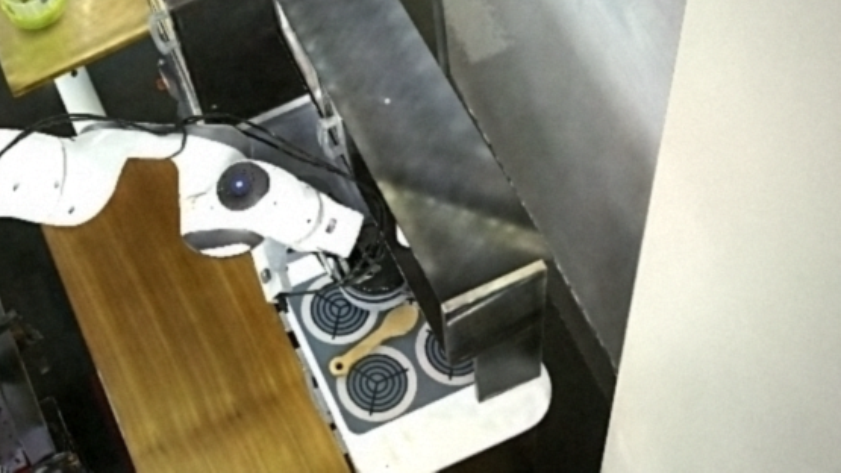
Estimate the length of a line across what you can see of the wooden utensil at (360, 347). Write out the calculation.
Real size ≈ 15.9 cm
Endpoints: (330, 369), (416, 309)
Apparent size = sqrt((416 - 330)^2 + (369 - 309)^2) = 105 px
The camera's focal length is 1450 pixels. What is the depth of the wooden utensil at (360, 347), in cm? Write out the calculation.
Distance = focal length * real size / apparent size = 1450 * 15.9 / 105 = 219.6 cm
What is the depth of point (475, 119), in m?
3.04
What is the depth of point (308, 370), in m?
2.22
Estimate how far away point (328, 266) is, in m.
1.97
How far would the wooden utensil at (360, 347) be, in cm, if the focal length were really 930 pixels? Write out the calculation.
Distance = focal length * real size / apparent size = 930 * 15.9 / 105 = 140.8 cm
